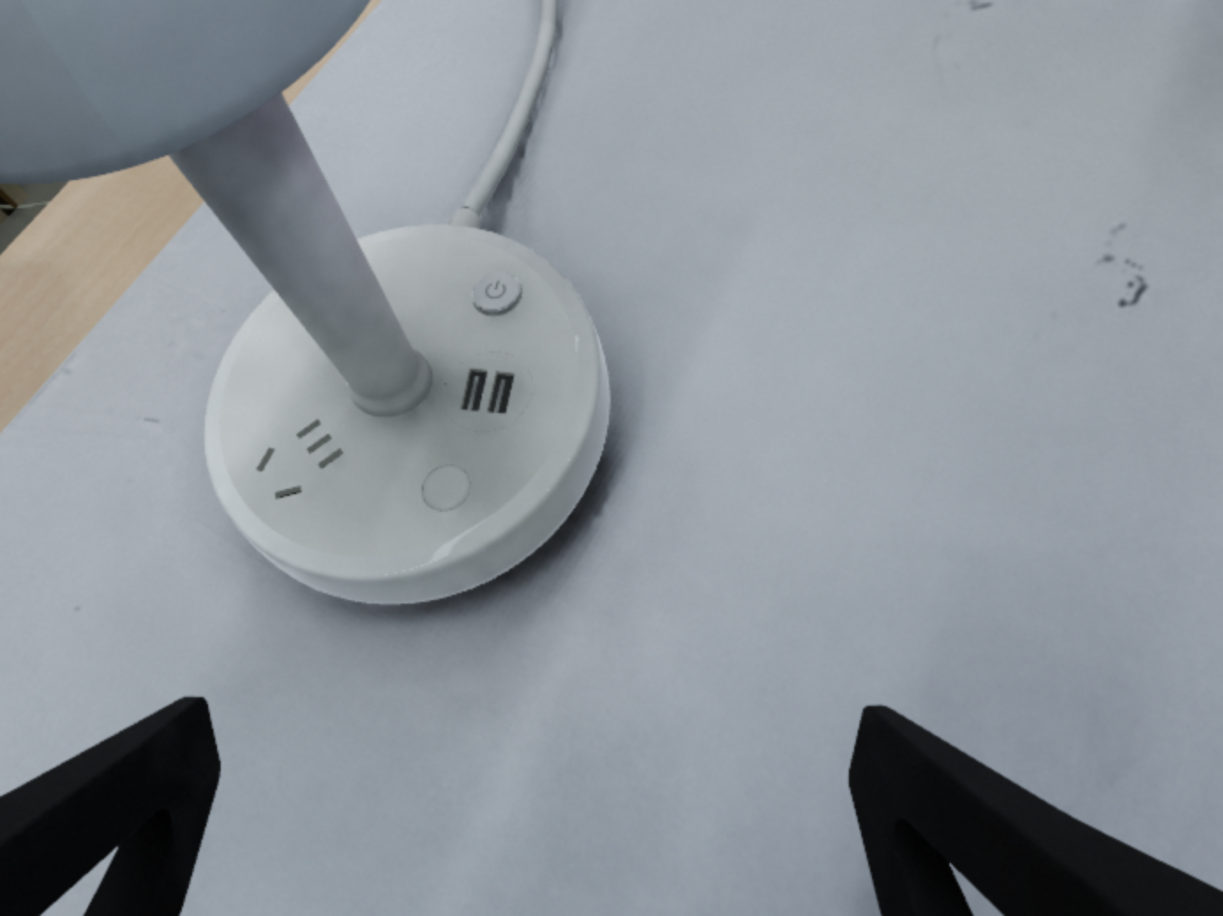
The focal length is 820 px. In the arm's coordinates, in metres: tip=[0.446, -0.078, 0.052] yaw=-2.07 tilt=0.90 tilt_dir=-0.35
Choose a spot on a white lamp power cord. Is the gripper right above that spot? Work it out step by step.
White lamp power cord: pixel (530, 90)
Where the gripper would land: (611, 794)
Error right in the image ~ -0.024 m
Error up in the image ~ 0.247 m
Image right, in the arm's axes = (cos(yaw), sin(yaw)) = (cos(-2.07), sin(-2.07)) = (-0.479, -0.878)
Image up, in the arm's axes = (-sin(yaw), cos(yaw)) = (0.878, -0.479)
Move = error right * image right + error up * image up = -0.024 * (-0.479, -0.878) + 0.247 * (0.878, -0.479) = (0.228, -0.097) m
New position = tip + move = (0.446, -0.078) + (0.228, -0.097) = (0.674, -0.175) m
Distance to move = sqrt(0.228**2 + (-0.097)**2) = 0.248 m
Lined up (within 0.02 m)? 0.248 >= 0.02, so no
